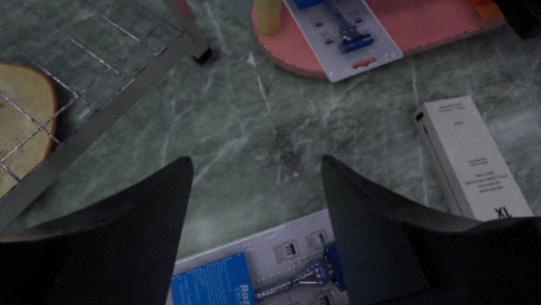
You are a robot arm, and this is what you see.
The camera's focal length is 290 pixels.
The lateral move that lines the hand up with the blue razor pack at (338, 13) is 94 mm right.
To line up with the white box at (461, 170), the gripper must shift right.
Laterally, the point at (6, 140) lies away from the gripper tips by 290 mm left.
